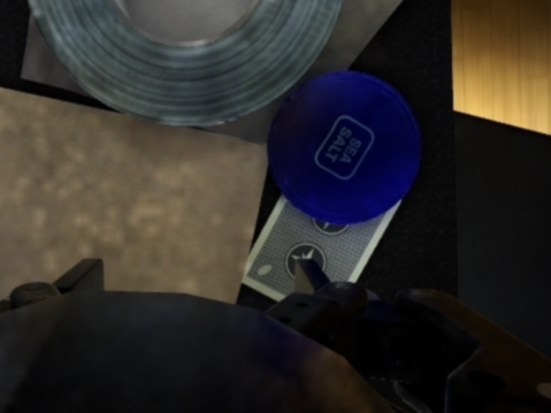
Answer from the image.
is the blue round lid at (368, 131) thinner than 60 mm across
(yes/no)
no

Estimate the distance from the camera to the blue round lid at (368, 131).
274 mm

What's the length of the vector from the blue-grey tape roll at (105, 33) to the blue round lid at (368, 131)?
150 mm

